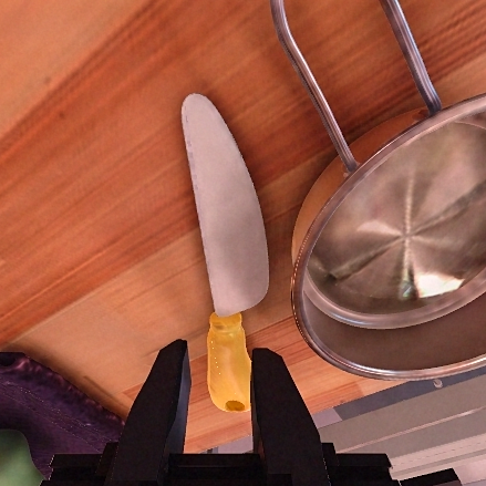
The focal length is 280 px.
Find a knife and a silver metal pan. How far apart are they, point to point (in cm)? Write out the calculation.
Knife: pixel (233, 236), depth ≈ 10.2 cm
Silver metal pan: pixel (401, 219), depth ≈ 10.3 cm
Difference in the image plane ≈ 6.2 cm
Depth difference = 10.3 − 10.2 = 0.1 cm
Total distance = √(difference in the image plane² + depth difference²) = √(6.2² + 0.1²) = 6.2 cm
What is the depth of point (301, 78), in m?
0.060
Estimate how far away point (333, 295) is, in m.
0.121
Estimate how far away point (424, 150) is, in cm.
9.1
